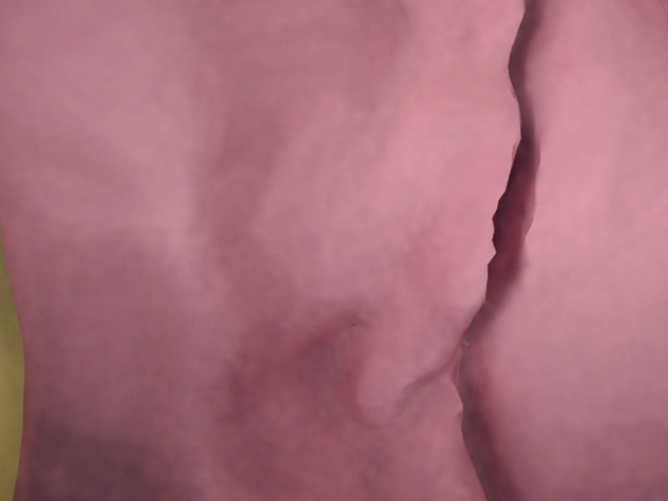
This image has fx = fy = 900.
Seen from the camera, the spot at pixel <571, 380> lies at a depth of 85 millimetres.
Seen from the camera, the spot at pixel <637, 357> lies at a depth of 86 millimetres.
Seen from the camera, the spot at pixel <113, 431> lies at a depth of 83 millimetres.
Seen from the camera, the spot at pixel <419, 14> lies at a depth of 85 millimetres.
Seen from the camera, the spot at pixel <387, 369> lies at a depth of 84 millimetres.
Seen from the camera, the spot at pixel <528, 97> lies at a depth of 85 millimetres.
